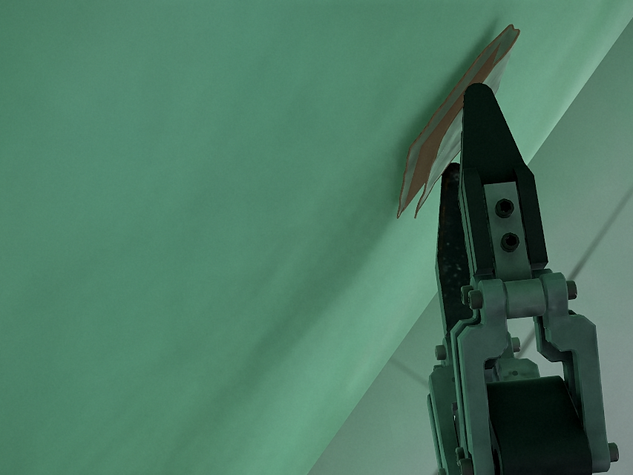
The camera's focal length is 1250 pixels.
pixel (x=585, y=390) depth estimate ... 0.335 m
direct distance pixel (x=543, y=318)–pixel (x=536, y=455) ... 0.037 m
depth of pixel (x=592, y=454) ... 0.334 m
front-most of pixel (x=434, y=410), pixel (x=536, y=455) ... pixel (x=536, y=455)
depth to pixel (x=484, y=184) ... 0.359 m
true distance pixel (x=543, y=248) to pixel (x=585, y=390) ... 0.041 m
